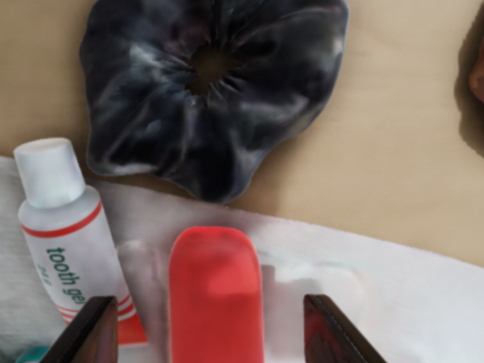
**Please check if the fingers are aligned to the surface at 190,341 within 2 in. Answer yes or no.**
Yes

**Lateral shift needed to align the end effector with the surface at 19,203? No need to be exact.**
3 in to the left

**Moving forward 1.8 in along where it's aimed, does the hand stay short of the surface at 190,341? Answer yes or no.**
No

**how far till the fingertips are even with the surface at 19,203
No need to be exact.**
~1 in

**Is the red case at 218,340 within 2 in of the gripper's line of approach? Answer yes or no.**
Yes

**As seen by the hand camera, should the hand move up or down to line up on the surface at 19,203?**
Up

